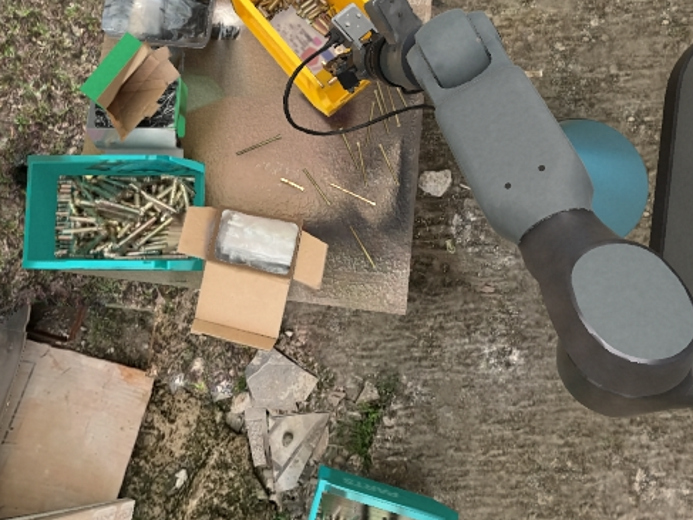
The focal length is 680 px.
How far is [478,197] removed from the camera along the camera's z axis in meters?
0.64

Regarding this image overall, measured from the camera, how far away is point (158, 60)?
0.97 m

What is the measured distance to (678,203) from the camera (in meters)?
1.15

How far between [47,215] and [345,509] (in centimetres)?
71.2

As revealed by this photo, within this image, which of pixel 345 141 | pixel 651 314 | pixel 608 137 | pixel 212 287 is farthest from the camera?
pixel 608 137

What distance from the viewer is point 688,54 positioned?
1.20m

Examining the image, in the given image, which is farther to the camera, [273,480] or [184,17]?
[273,480]

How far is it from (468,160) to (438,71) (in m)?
0.12

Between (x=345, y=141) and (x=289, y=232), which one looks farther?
(x=345, y=141)

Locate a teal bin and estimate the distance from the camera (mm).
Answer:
[41,227], 947 mm

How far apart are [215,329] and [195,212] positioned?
169 millimetres

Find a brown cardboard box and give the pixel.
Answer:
[224,295]

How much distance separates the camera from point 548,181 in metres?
0.61

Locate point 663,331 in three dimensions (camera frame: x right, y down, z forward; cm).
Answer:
(21.9, 4.8, 50.7)

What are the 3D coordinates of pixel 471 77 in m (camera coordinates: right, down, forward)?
(0.131, -0.193, 0.723)

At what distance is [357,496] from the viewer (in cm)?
114.3

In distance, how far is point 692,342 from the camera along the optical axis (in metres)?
0.50

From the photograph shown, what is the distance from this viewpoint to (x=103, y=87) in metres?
0.93

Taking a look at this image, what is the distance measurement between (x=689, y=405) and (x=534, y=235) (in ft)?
0.55
